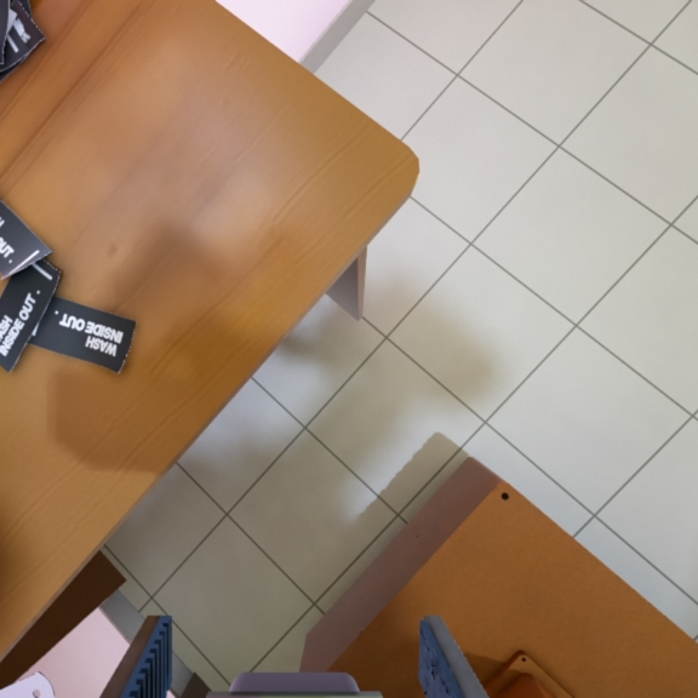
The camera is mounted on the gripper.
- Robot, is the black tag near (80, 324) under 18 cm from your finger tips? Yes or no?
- No
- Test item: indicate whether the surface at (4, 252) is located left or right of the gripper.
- Left
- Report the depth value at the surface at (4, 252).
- 31.3 cm
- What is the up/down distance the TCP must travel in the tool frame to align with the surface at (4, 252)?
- Up: 18.2 cm
